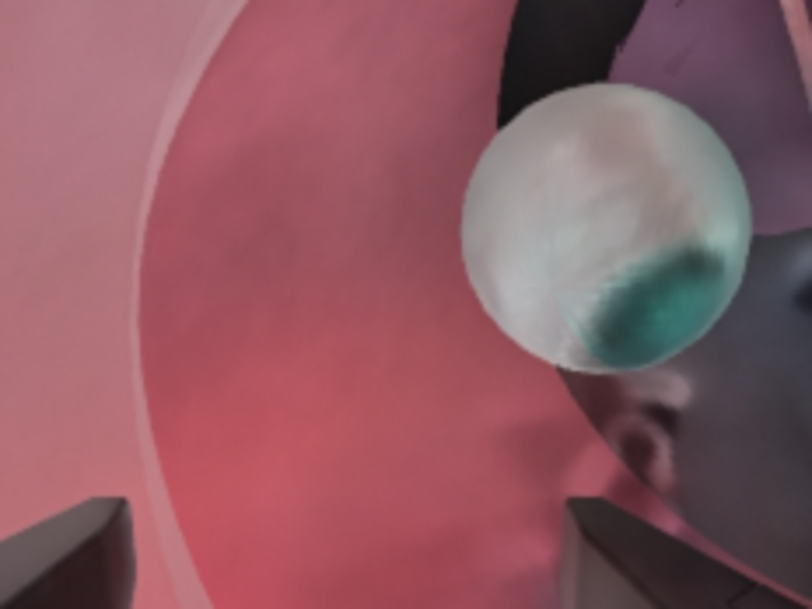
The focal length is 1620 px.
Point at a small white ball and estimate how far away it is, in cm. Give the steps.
Position in the image: (582, 211)
Edge pixels: (504, 330), (708, 126)
Span in the image = sqrt((708 - 504)**2 + (330 - 126)**2) = 288 px
Physical span ~ 4.0 cm
Depth = focal length * physical span / span in the image = 1620 * 4.0 / 288 = 22.5 cm
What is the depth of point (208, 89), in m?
0.191
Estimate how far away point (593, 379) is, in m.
0.283
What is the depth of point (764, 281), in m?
0.257
